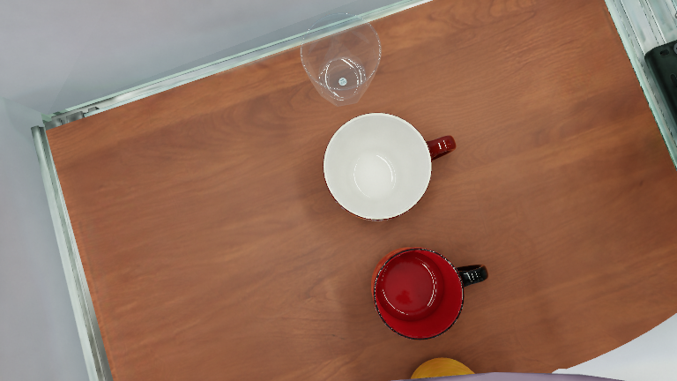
| estimated depth of the point at <318, 317> | 52.2 cm |
| the point at <318, 317> to the point at <233, 101> straight line | 28.1 cm |
| point-to-point distance the red cup located at <415, 310>–the clear cup located at <329, 61> | 31.1 cm |
| the red cup located at <415, 310> distance from viewpoint | 51.2 cm |
| range to the clear cup located at <329, 61> | 54.0 cm |
| camera depth of the point at <152, 214> | 54.2 cm |
